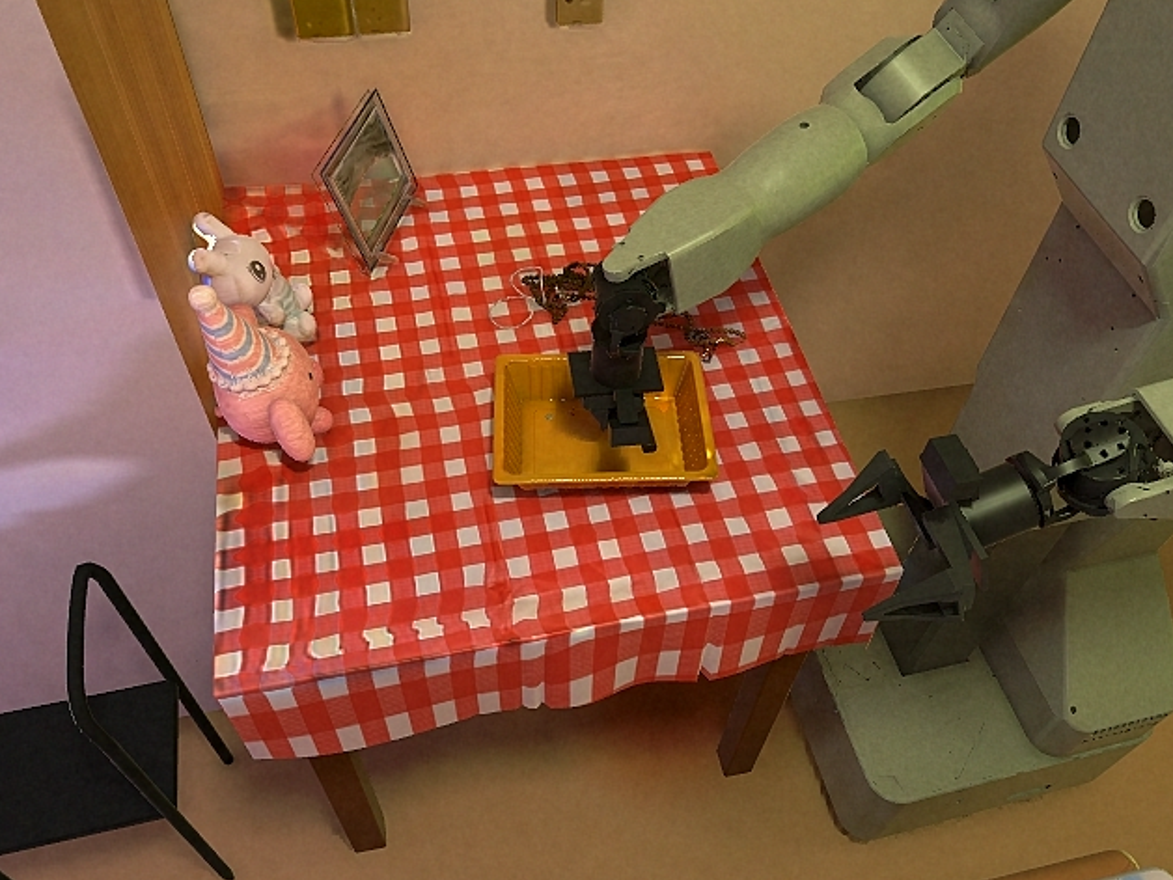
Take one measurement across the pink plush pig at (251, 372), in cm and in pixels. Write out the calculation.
Actual size ~ 13.1 cm
Edge pixels: (219, 417), (282, 330)
Apparent size = sqrt((282 - 219)**2 + (417 - 330)**2) = 107 px
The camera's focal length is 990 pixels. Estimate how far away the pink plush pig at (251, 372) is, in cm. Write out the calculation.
Distance from the camera = focal length * actual size / apparent size = 990 * 13.1 / 107 = 121.2 cm
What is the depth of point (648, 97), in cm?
154.6
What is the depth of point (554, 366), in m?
1.258
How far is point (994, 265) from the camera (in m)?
2.033
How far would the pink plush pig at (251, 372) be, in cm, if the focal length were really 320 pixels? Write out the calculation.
Distance from the camera = focal length * actual size / apparent size = 320 * 13.1 / 107 = 39.2 cm
